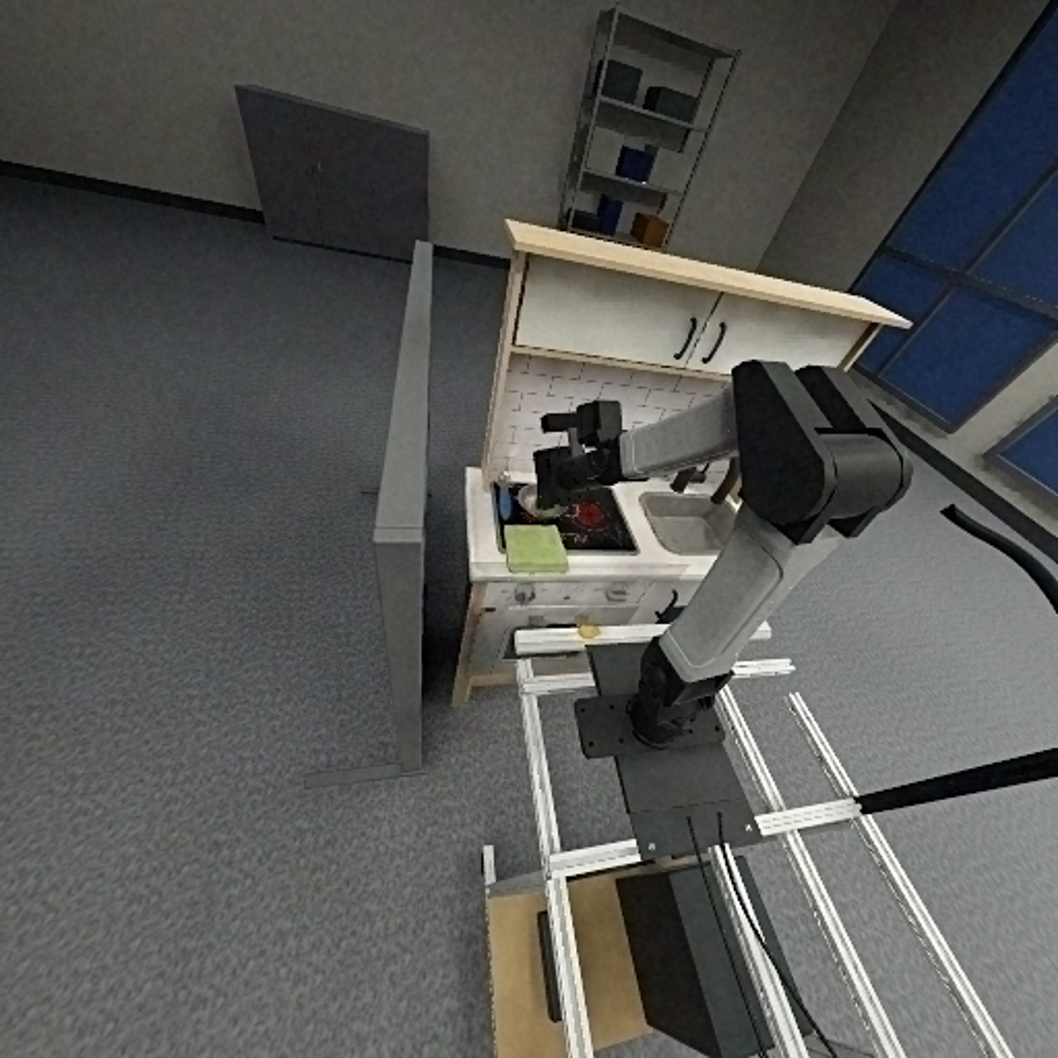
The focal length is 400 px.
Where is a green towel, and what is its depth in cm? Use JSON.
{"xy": [546, 542], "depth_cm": 72.4}
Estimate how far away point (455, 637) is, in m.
1.262
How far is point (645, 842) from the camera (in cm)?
44.8
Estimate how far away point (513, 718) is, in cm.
113.0
